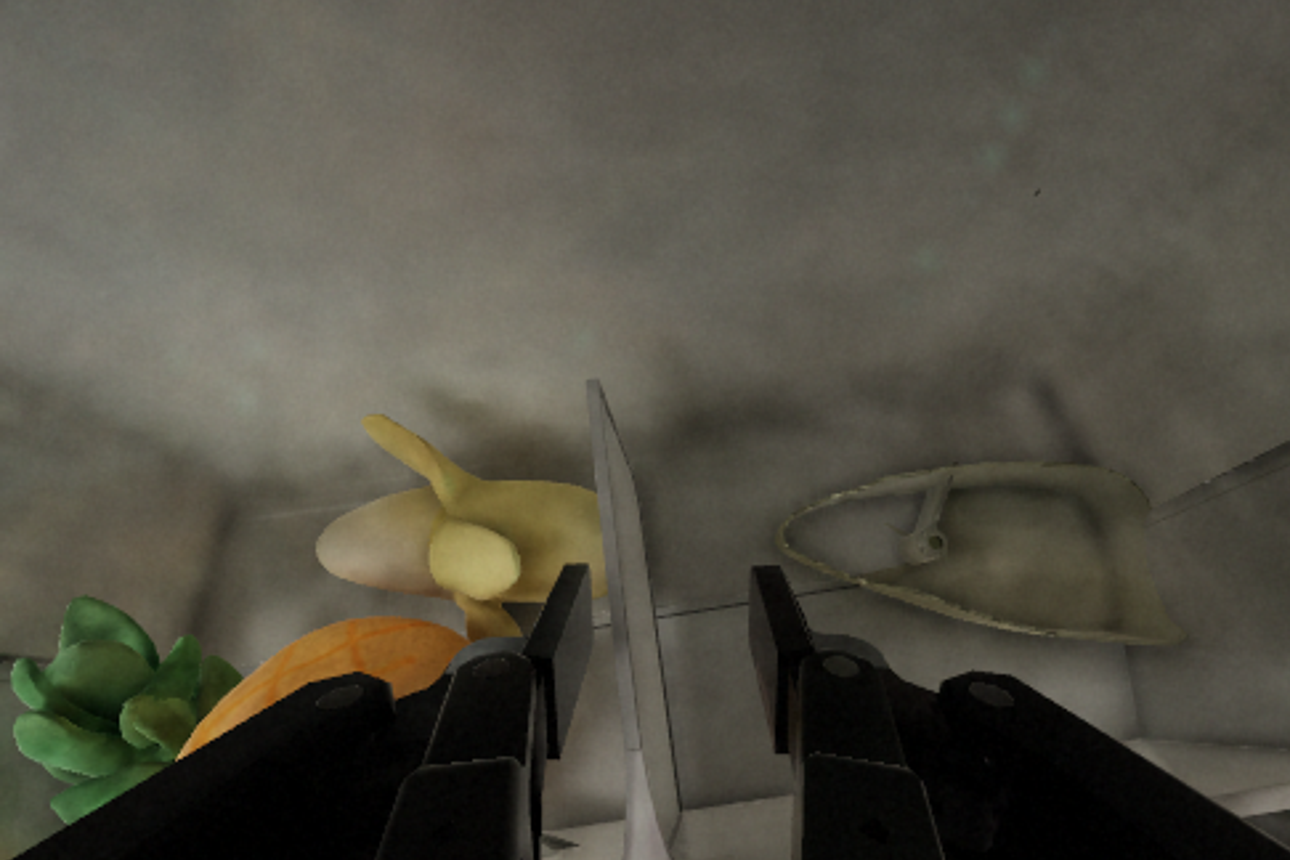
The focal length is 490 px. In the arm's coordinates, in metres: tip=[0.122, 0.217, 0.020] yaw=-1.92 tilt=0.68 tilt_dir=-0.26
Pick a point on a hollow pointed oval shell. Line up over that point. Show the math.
Hollow pointed oval shell: pixel (1033, 558)
Where the gripper would land: (691, 646)
Offset right in the image ≈ 0.149 m
Offset up in the image ≈ 0.035 m
Image right, in the arm's axes = (cos(yaw), sin(yaw)) = (cos(-1.92), sin(-1.92)) = (-0.342, -0.940)
Image up, in the arm's axes = (-sin(yaw), cos(yaw)) = (0.940, -0.342)
Move = offset right × image right + offset up × image up = 0.149 × (-0.342, -0.940) + 0.035 × (0.940, -0.342) = (-0.018, -0.152) m
Target = tip + move = (0.122, 0.217) + (-0.018, -0.152) = (0.104, 0.065) m
Distance to move = √((-0.018)² + (-0.152)²) = 0.153 m
Lined up already (within 0.02 m)? 0.153 ≥ 0.02, so no
